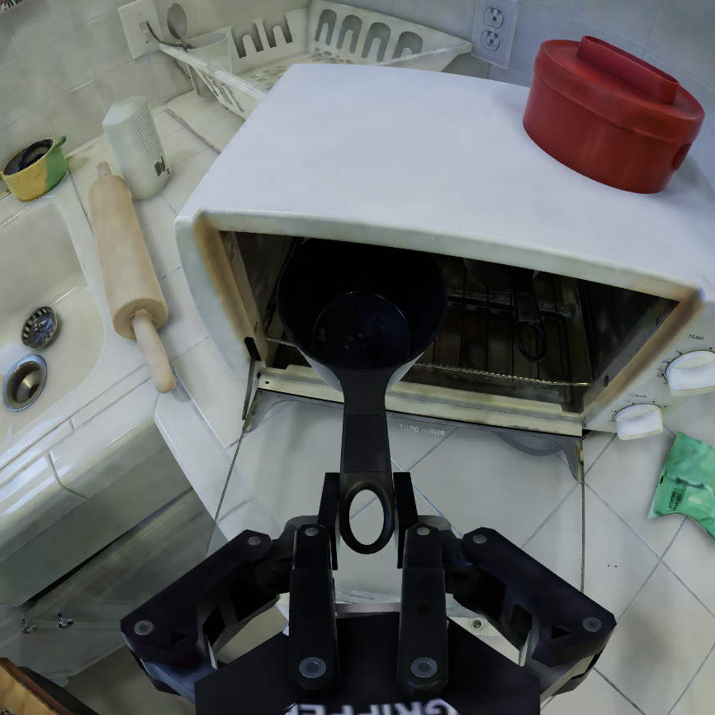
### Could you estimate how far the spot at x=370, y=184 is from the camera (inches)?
8.5 inches

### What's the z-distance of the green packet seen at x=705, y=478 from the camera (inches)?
11.7 inches

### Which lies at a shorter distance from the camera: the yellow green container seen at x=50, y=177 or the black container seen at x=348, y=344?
The black container

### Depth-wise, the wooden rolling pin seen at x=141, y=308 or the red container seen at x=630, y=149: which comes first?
The red container

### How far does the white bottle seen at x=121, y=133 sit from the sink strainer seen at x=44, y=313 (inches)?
16.8 inches

